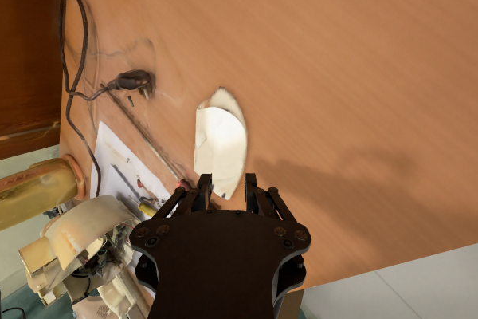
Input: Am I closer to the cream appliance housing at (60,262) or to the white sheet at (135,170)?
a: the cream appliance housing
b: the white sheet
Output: b: the white sheet
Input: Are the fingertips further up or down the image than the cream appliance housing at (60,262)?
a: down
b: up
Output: b: up
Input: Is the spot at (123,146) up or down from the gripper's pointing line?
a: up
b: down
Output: b: down
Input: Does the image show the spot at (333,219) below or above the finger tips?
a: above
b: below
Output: b: below
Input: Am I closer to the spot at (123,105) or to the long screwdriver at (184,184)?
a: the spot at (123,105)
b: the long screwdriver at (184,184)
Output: b: the long screwdriver at (184,184)
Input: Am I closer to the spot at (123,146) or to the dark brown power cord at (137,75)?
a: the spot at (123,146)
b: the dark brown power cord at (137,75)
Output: b: the dark brown power cord at (137,75)
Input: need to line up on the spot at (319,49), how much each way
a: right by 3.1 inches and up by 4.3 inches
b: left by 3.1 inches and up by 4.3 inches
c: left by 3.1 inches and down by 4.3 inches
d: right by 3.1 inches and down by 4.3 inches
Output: a: right by 3.1 inches and up by 4.3 inches
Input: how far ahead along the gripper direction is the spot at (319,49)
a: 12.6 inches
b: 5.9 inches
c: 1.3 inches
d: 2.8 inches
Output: c: 1.3 inches
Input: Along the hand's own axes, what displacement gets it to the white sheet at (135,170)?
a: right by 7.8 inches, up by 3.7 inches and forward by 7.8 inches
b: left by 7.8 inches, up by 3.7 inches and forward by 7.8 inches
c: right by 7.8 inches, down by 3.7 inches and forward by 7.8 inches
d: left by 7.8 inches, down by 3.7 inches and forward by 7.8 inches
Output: d: left by 7.8 inches, down by 3.7 inches and forward by 7.8 inches
